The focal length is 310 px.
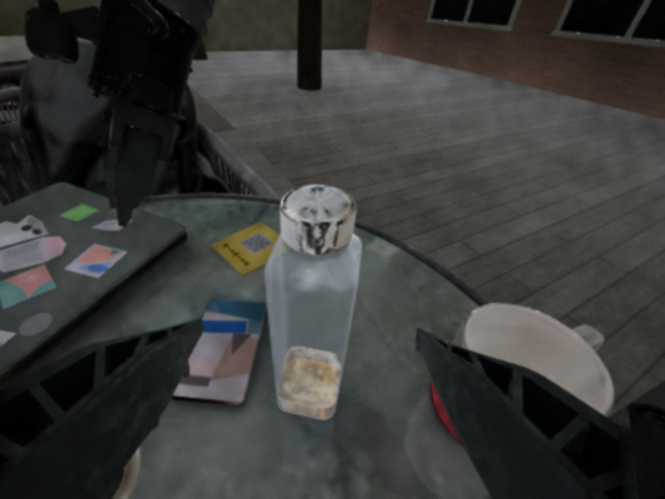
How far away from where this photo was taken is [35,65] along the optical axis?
1.562 feet

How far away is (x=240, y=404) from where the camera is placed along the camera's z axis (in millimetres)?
253

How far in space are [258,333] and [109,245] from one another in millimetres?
217

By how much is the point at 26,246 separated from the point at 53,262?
0.168 feet

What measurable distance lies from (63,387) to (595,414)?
0.381 feet

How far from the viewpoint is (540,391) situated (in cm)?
7.7

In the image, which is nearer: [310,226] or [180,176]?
[310,226]

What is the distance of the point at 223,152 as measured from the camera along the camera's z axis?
650 millimetres

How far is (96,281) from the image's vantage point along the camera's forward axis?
310mm

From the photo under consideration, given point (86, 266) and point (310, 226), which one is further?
point (86, 266)

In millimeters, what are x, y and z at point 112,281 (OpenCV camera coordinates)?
(-232, 34, 312)

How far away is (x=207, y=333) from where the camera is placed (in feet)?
0.977

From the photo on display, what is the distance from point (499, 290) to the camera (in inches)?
57.10

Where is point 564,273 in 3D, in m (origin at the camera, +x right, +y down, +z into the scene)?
(1.109, 0.118, 1.584)

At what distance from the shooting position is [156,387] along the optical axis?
83mm

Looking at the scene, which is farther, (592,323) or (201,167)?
(592,323)
